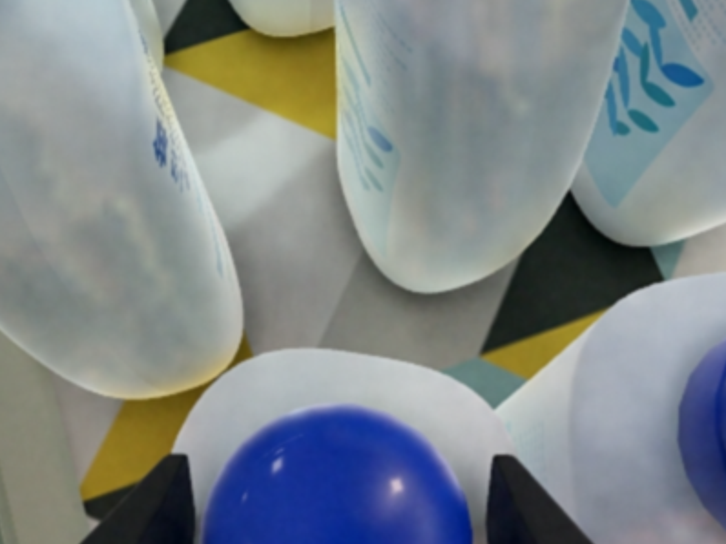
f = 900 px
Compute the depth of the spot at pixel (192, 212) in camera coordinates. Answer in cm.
approximately 23 cm

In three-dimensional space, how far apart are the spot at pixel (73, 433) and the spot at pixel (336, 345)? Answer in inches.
approximately 4 in

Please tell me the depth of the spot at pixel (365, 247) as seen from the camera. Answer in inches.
approximately 14 in

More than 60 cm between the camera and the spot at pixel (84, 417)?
no

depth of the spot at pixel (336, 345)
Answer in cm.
approximately 35 cm

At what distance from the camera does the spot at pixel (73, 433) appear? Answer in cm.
approximately 34 cm

